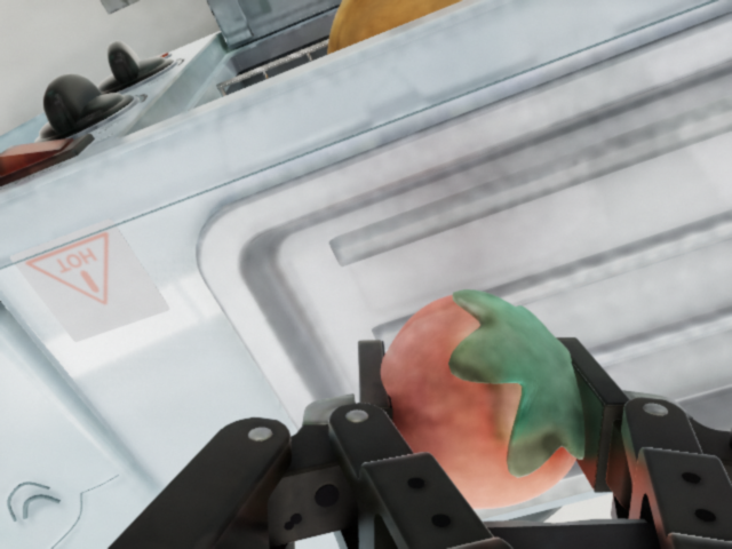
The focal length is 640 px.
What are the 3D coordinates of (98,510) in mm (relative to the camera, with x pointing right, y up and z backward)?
(-95, -84, -229)

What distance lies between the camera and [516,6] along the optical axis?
14.9cm

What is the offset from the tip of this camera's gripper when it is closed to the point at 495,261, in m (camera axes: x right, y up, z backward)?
(0.013, 0.030, -0.022)

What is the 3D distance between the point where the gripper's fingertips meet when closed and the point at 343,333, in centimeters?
4.9

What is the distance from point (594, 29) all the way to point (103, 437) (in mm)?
191

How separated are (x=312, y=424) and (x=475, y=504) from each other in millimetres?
42

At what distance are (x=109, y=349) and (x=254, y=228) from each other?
0.066m

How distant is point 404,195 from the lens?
0.597ft

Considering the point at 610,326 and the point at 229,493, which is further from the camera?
the point at 610,326

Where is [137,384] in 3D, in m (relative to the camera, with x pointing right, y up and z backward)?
(-0.073, -0.035, -0.206)

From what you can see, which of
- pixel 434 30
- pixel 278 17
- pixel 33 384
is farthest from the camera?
pixel 278 17

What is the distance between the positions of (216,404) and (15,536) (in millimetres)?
99

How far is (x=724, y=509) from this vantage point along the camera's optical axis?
0.292ft

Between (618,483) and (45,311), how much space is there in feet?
0.531

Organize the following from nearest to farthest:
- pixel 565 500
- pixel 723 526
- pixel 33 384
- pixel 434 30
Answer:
pixel 723 526
pixel 434 30
pixel 33 384
pixel 565 500

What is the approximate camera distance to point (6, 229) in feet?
0.581

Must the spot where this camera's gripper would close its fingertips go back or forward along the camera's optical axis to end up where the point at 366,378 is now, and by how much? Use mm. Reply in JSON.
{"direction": "back", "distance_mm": 27}

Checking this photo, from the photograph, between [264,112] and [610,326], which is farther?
[610,326]

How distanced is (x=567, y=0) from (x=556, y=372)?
85 millimetres

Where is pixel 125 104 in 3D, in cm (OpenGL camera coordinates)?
(-8.0, 5.7, -21.4)

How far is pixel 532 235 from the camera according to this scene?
0.621ft

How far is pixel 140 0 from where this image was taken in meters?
0.334

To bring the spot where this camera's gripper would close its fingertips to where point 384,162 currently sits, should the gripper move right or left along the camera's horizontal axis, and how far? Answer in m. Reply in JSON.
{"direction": "left", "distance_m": 0.022}

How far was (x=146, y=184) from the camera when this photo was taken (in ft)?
0.560

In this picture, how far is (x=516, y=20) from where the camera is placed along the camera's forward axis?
151 millimetres

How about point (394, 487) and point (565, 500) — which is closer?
point (394, 487)

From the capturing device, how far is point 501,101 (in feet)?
0.512
